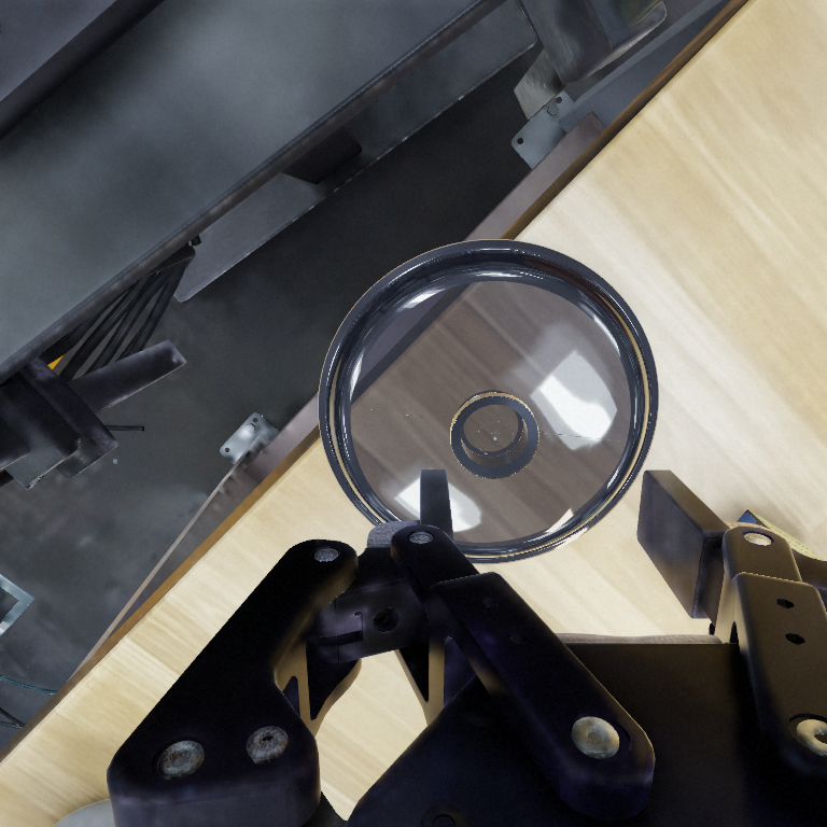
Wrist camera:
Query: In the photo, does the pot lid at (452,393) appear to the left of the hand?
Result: Yes
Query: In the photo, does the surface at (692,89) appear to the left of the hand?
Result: No
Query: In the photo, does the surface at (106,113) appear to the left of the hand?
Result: Yes
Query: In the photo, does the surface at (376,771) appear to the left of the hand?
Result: Yes
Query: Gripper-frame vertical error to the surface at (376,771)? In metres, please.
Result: Go 0.168 m down.
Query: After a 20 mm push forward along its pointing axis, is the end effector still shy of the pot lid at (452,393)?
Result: Yes
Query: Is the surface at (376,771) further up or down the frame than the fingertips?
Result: In the frame, the surface at (376,771) appears further down.
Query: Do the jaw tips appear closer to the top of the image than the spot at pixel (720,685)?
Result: Yes.
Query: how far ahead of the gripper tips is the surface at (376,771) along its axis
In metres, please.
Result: Around 0.060 m forward.
